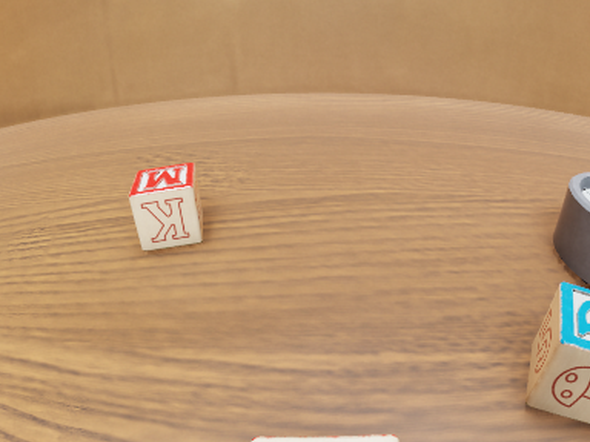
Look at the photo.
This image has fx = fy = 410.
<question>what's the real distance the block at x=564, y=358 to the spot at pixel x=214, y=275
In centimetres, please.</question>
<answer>13.4</answer>
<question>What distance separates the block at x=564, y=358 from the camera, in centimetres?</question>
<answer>9.1</answer>
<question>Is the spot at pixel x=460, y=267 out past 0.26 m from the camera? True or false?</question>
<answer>false</answer>
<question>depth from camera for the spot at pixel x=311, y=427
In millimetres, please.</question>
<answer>106</answer>
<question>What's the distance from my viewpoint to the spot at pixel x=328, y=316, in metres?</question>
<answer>0.146</answer>
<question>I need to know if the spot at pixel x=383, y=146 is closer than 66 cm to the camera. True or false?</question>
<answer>true</answer>
